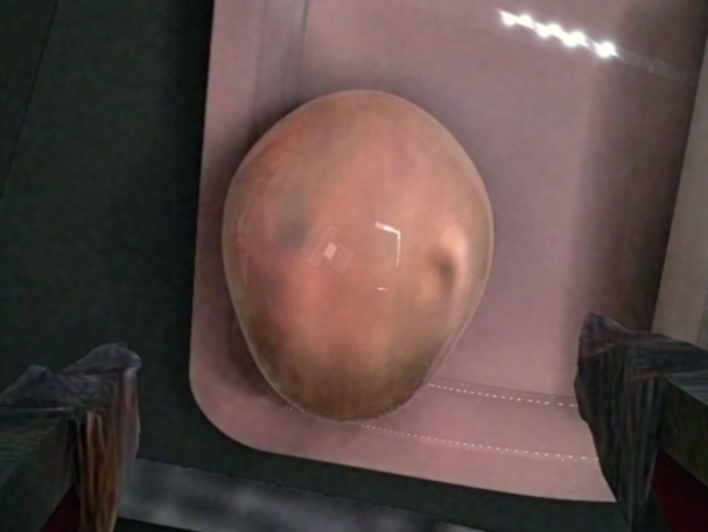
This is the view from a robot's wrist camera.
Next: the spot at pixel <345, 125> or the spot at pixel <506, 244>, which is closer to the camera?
spot at pixel <345, 125>
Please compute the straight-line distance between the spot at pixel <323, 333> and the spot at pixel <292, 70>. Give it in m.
0.046
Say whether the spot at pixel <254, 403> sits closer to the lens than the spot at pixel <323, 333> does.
Nope
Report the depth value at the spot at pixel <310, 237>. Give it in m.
0.140
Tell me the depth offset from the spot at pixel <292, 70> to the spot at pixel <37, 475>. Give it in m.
-0.061
